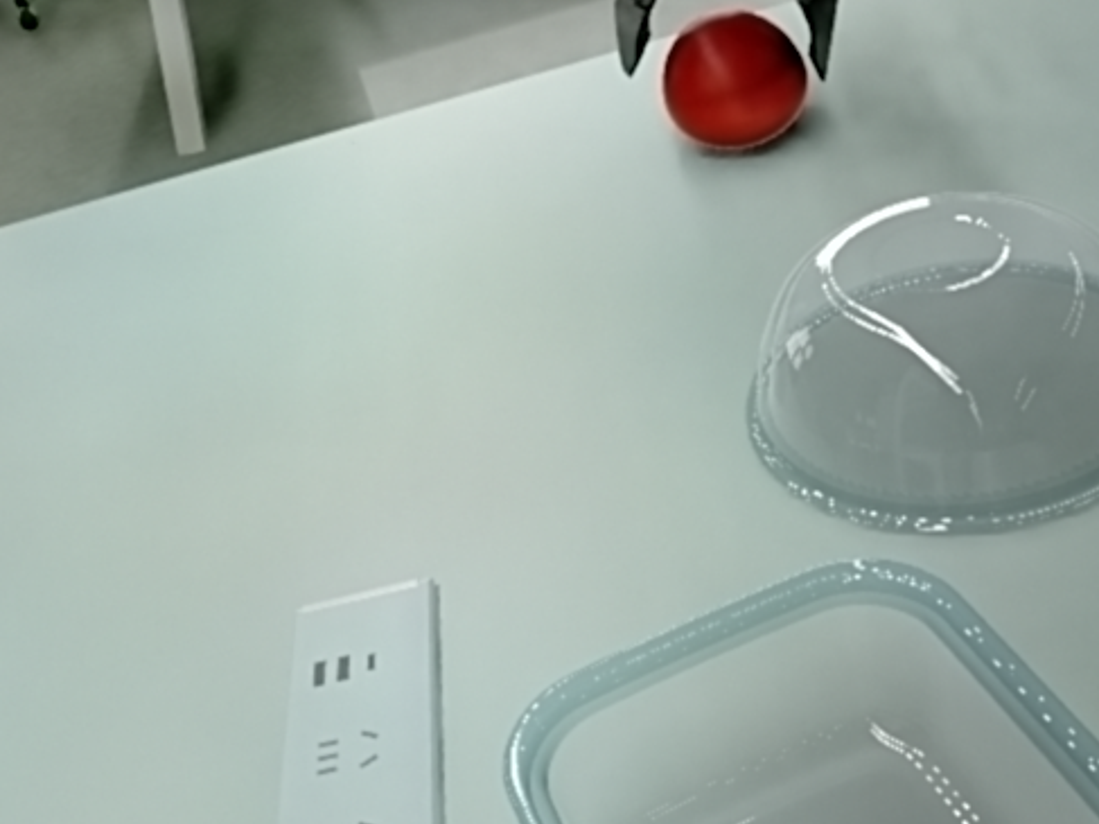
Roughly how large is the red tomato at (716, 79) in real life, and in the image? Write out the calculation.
True size ≈ 7.5 cm
Edges: (661, 79), (807, 79)
Apparent size = 807 − 661 = 146 px
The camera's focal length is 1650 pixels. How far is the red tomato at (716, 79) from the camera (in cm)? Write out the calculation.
Distance from the camera = focal length × true size ÷ apparent size = 1650 × 7.5 ÷ 146 = 84.8 cm
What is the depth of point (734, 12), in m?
0.86
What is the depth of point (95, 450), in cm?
81.9
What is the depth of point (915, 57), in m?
0.90
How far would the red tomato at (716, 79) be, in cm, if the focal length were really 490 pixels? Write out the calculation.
Distance from the camera = focal length × true size ÷ apparent size = 490 × 7.5 ÷ 146 = 25.2 cm
